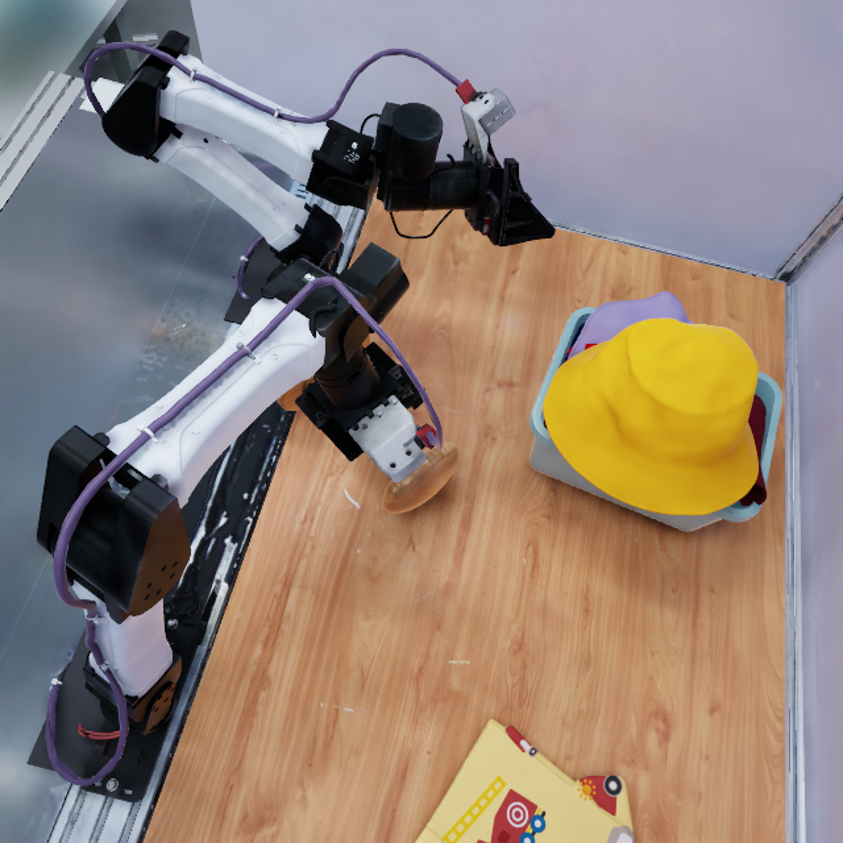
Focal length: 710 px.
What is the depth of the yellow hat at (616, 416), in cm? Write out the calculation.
Physical span ≈ 21.8 cm
Edge pixels: (544, 416), (749, 416)
Apparent span = 749 − 544 = 205 px
Distance from the camera = focal length × physical span ÷ apparent span = 710 × 21.8 ÷ 205 = 75.5 cm
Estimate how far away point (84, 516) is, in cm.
51.3
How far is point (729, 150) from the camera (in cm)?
108.8
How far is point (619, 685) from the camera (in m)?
0.878
